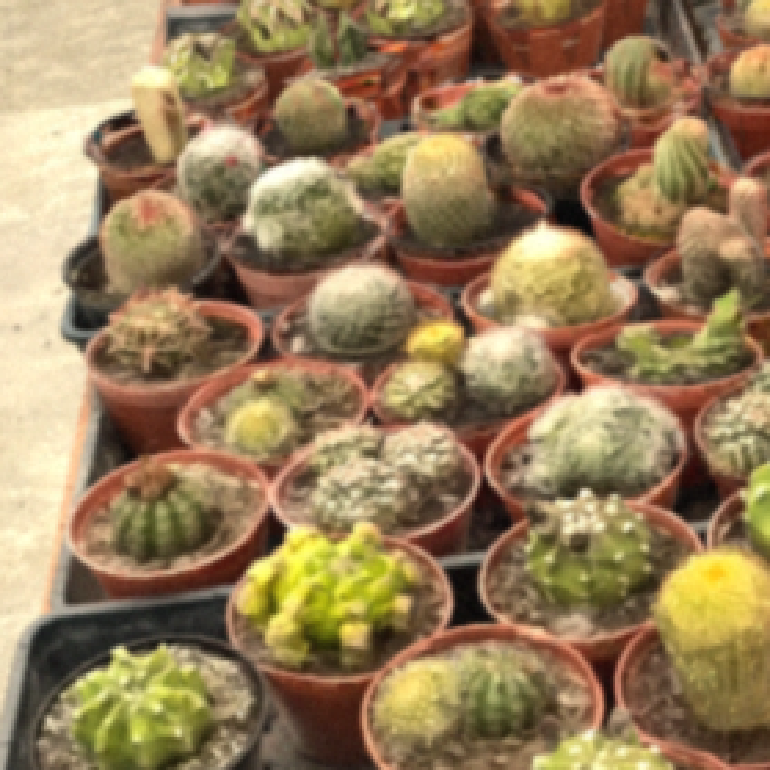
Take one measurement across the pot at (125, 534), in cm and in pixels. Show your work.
True size ≈ 9.9 cm
Opposite edges: (66, 534), (270, 509)
Apparent size = √((270 − 66)² + (534 − 509)²) = 206 px
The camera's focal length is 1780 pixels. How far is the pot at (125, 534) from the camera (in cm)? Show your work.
Depth = focal length × true size ÷ apparent size = 1780 × 9.9 ÷ 206 = 85.5 cm
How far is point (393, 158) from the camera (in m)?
1.13
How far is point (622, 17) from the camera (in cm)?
144.4
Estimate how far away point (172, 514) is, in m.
0.85
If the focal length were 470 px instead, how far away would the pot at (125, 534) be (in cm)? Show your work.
Depth = focal length × true size ÷ apparent size = 470 × 9.9 ÷ 206 = 22.6 cm
